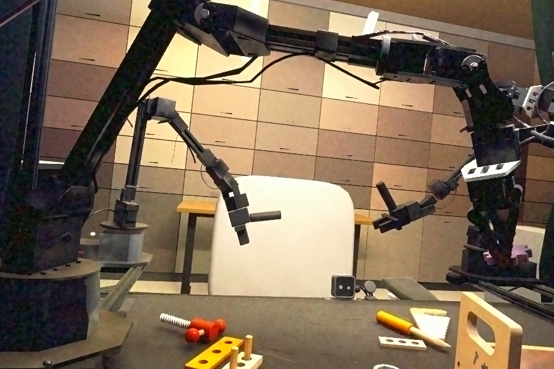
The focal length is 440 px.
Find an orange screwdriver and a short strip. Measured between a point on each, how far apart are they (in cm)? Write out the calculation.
Orange screwdriver: at (412, 328), depth ≈ 73.1 cm
Short strip: at (393, 343), depth ≈ 68.0 cm
Offset across the image ≈ 3.9 cm
Depth offset = 73.1 - 68.0 = 5.1 cm
Distance = √(offset across the image² + depth offset²) = √(3.9² + 5.1²) = 6.4 cm
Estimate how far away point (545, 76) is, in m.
1.33
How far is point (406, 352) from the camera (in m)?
0.66
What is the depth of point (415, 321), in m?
0.81
